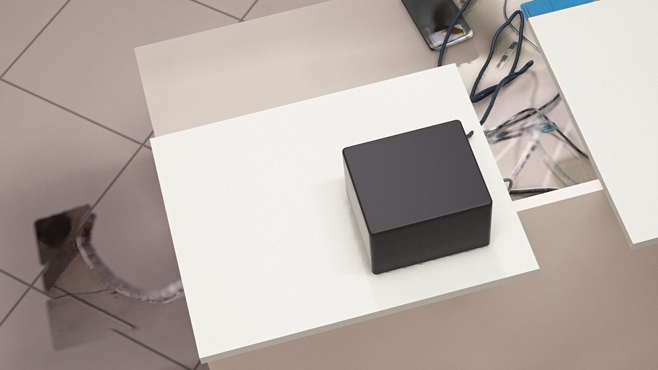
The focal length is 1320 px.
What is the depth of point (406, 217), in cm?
152.4
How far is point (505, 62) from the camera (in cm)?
205.5
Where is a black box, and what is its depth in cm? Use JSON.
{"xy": [398, 187], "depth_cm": 154.8}
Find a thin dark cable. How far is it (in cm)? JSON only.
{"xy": [516, 115], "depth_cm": 198.4}
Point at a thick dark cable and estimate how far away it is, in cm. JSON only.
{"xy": [496, 90], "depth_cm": 184.4}
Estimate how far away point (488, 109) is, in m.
1.774
